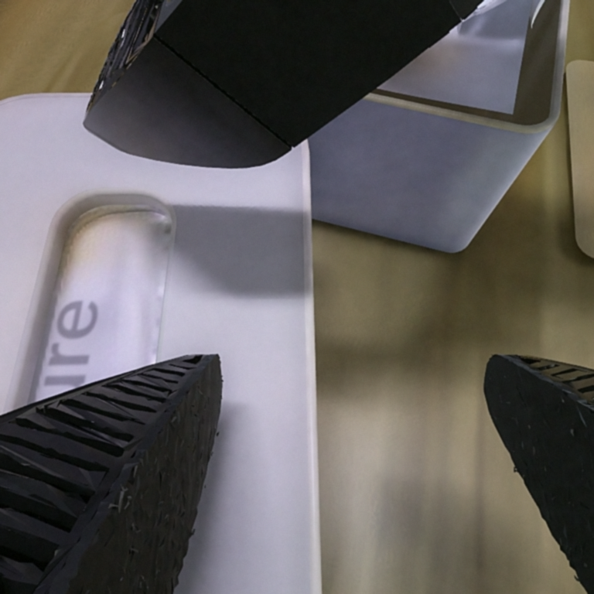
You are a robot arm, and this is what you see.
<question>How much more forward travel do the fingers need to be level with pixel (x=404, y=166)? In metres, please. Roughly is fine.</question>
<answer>roughly 0.10 metres</answer>
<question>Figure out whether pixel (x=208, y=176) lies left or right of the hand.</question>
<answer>left</answer>
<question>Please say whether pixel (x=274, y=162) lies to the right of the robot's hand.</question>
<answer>nope</answer>
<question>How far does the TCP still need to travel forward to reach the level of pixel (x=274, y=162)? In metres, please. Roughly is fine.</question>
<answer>roughly 0.06 metres</answer>
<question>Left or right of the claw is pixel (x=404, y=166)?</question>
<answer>right</answer>
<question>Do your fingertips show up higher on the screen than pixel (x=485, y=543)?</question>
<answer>yep</answer>
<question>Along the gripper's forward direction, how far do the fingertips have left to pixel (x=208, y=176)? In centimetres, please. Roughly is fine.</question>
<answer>roughly 6 centimetres</answer>
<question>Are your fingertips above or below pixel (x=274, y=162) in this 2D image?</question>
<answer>below</answer>
